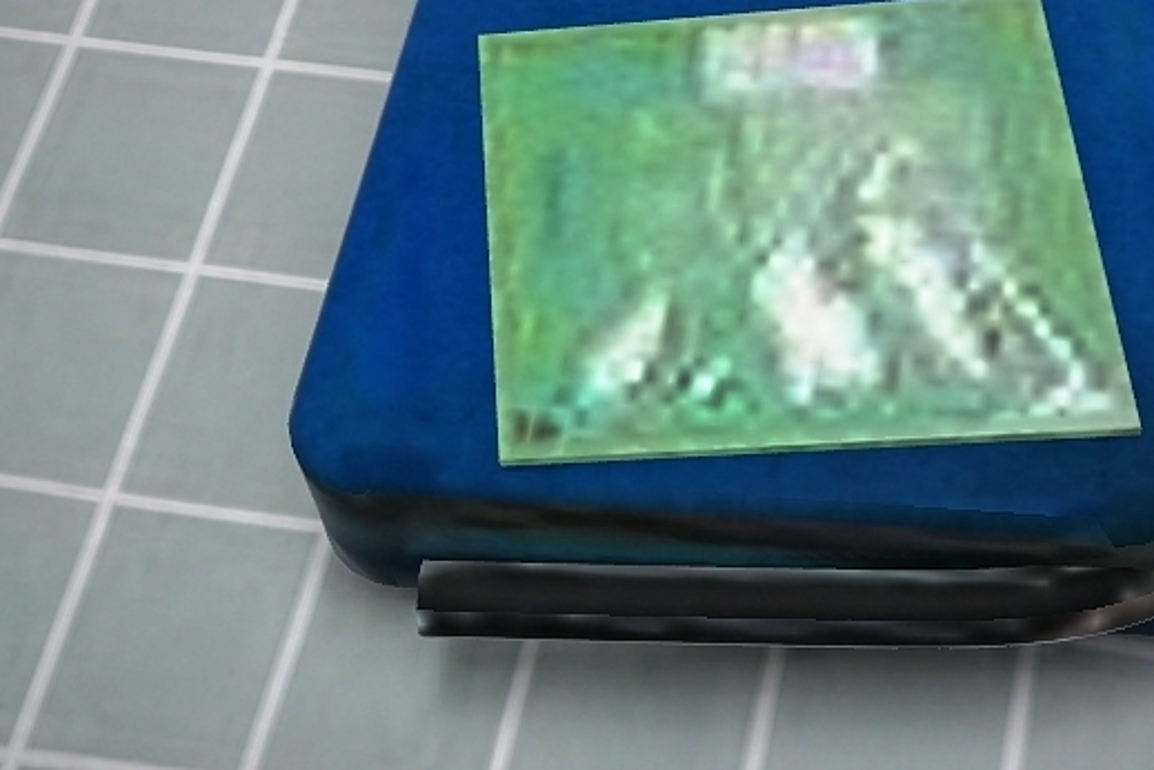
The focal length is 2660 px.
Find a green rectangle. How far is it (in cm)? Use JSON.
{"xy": [728, 199], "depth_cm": 41.6}
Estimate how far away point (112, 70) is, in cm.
49.8
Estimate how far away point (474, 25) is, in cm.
44.2
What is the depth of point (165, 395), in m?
0.455
